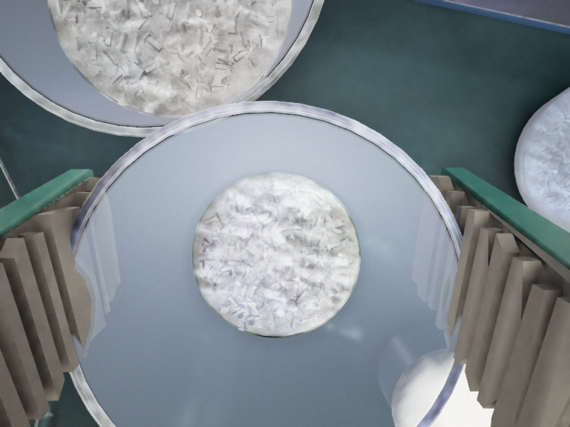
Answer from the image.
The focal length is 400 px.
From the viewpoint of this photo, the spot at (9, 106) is 12 cm away.
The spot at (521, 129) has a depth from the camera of 12 cm.
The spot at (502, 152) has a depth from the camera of 12 cm.
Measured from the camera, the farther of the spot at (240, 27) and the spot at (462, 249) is the spot at (240, 27).
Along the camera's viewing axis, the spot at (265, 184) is 10 cm out.
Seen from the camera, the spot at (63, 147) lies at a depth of 12 cm.
